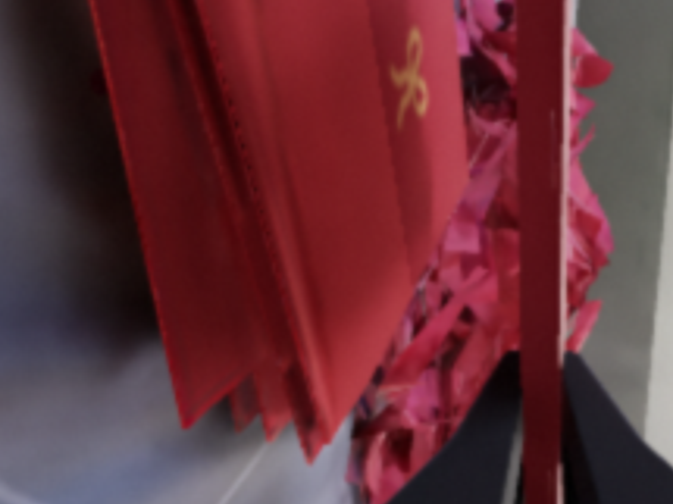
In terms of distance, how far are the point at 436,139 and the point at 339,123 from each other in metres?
0.082

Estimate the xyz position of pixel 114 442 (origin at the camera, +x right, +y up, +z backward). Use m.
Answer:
(-0.042, -0.040, -0.169)

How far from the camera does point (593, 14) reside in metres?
1.160

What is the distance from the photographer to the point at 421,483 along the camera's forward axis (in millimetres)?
70

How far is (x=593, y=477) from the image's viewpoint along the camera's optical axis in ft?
0.215

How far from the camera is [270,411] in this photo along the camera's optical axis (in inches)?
8.14

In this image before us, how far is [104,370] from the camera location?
0.547 feet

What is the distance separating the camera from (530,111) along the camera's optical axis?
0.225 feet

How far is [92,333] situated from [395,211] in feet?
0.291

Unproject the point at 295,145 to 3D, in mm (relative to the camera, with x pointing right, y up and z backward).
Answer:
(-5, 25, -153)

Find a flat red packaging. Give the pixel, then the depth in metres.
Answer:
[549, 26], 0.061 metres

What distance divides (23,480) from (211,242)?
2.12 inches

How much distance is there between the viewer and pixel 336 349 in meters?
0.185

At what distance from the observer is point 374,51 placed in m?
0.181
